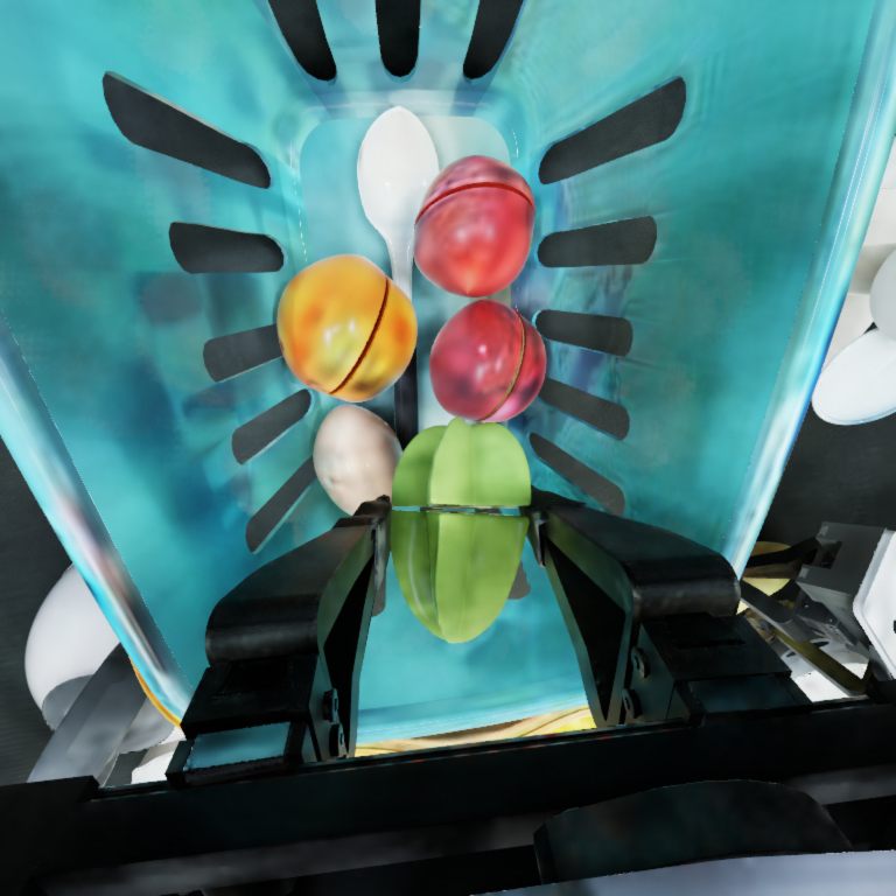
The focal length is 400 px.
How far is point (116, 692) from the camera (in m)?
0.165
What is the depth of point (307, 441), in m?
0.197
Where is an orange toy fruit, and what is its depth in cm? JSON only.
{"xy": [329, 349], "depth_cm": 14.8}
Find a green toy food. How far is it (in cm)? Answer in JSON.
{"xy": [462, 572], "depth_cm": 12.9}
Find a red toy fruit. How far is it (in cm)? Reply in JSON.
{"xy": [480, 334], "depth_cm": 16.3}
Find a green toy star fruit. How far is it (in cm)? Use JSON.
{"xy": [471, 469], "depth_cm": 13.3}
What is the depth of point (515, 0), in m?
0.162
